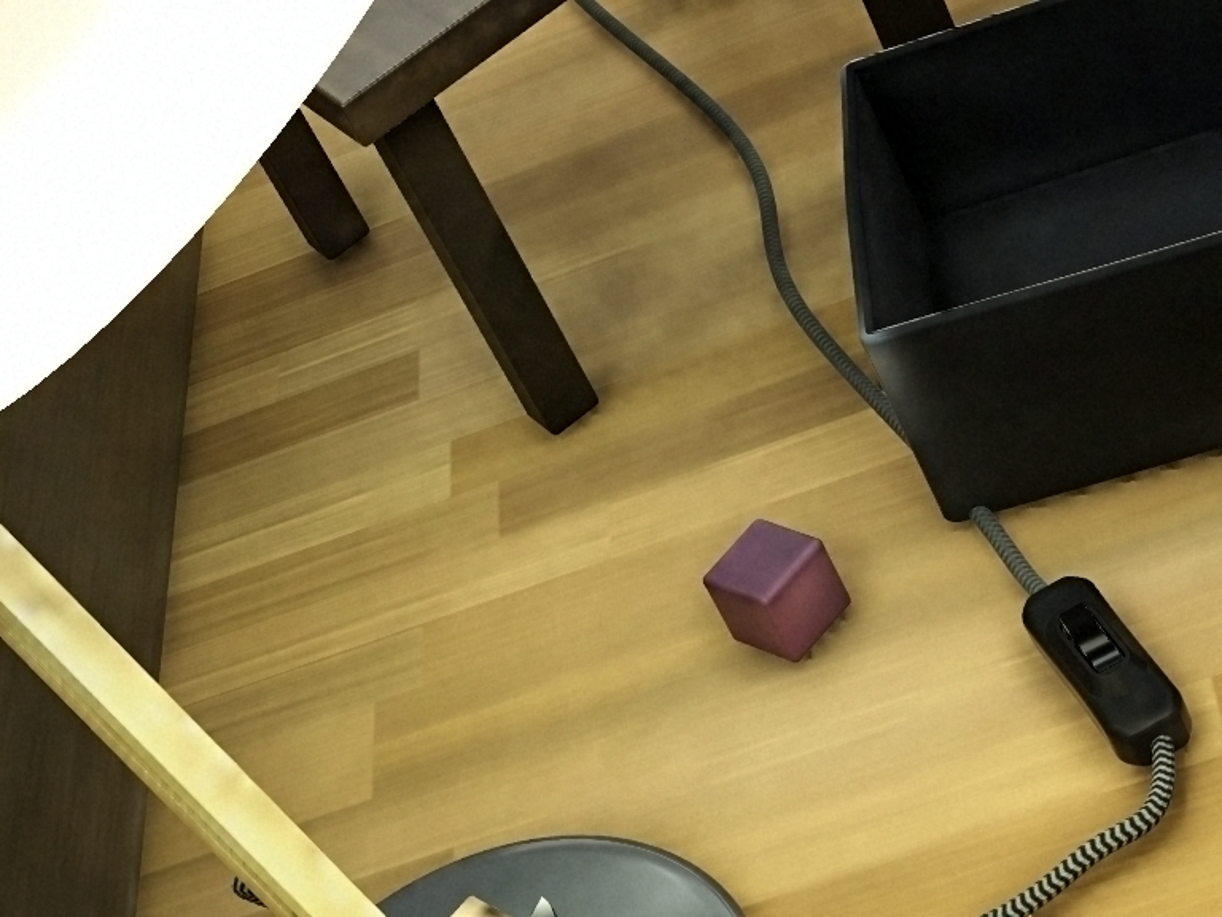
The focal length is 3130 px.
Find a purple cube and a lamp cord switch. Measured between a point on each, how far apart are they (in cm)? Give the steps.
Purple cube: pixel (767, 613), depth ≈ 83.4 cm
Lamp cord switch: pixel (1122, 671), depth ≈ 77.1 cm
Gap in the image plane ≈ 8.5 cm
Depth gap = 83.4 - 77.1 = 6.3 cm
Total distance = √(gap in the image plane² + depth gap²) = √(8.5² + 6.3²) = 10.6 cm
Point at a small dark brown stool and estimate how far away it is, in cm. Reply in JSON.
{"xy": [357, 99], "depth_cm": 86.9}
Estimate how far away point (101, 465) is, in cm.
97.4
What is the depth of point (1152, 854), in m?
0.75
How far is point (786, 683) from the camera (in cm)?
84.4
